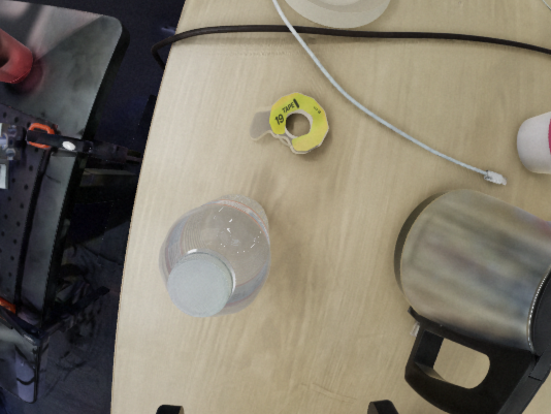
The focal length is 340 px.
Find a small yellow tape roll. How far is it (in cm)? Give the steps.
Pixel: (266, 120)
Opposite edges: (254, 109), (326, 132)
Apparent size = sqrt((326 - 254)^2 + (132 - 109)^2) = 76 px
Actual size: about 7.0 cm
Depth = focal length * actual size / apparent size = 340 * 7.0 / 76 = 31.3 cm
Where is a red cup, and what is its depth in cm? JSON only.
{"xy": [0, 59], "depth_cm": 30.9}
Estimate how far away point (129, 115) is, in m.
1.164
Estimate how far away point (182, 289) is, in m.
0.141
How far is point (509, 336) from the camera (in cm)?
16.4
